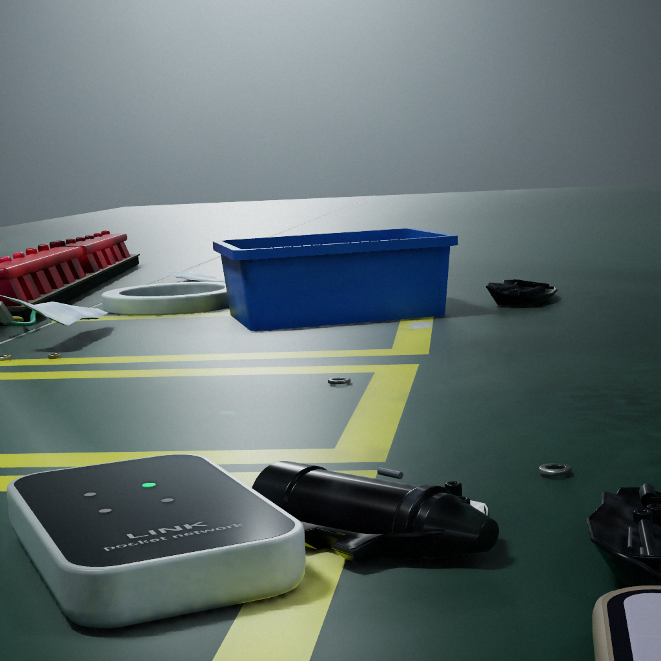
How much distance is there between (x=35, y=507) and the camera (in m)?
0.33

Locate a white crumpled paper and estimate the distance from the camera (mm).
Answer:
(68,315), 734 mm

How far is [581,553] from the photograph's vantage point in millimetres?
320

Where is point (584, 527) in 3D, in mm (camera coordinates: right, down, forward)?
(70, 54, 341)

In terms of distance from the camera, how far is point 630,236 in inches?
52.46

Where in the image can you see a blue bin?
(410,264)

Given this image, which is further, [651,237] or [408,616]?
[651,237]

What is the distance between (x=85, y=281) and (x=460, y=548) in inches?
29.63

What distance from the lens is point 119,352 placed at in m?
0.70

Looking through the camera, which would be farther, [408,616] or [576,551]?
[576,551]

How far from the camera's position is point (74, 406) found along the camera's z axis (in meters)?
0.55

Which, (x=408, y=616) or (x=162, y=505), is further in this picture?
(x=162, y=505)

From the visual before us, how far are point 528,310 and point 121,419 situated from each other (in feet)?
1.15

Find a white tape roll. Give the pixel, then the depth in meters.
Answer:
(166, 303), 0.847 meters

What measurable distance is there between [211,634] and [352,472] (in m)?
0.14

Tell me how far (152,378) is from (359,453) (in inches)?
7.80

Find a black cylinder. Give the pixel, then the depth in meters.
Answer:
(373, 512), 0.324 meters

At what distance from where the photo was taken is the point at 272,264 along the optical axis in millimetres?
742

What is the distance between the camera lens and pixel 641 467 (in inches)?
15.77

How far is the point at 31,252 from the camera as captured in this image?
0.97 metres

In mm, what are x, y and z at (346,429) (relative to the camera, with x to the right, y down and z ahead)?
(6, 38, 475)

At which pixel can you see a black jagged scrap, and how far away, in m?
(523,293), 0.803 m
